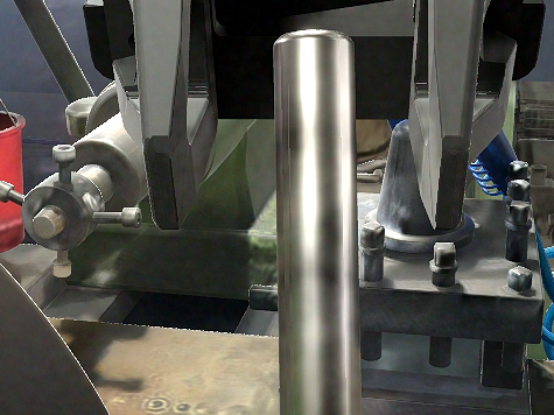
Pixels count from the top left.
What's the spatial distance between the surface at (259, 103) and the surface at (330, 44)? About 3.4 inches.
Depth estimate for the surface at (159, 118), please. About 4.6 inches.
Please verify whether the lens is less than 15 inches from the surface at (259, 103). Yes.
